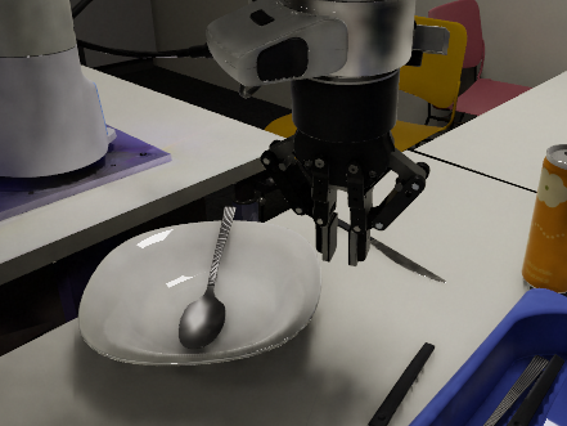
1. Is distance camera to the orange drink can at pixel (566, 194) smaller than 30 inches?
yes
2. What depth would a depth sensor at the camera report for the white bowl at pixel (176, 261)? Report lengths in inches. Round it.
24
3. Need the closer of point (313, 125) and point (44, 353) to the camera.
point (313, 125)
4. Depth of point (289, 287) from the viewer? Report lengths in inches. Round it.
22
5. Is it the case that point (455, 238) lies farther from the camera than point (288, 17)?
yes
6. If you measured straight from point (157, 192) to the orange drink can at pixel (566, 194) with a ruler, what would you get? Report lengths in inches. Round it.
19
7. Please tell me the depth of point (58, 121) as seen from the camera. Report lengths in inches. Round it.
28
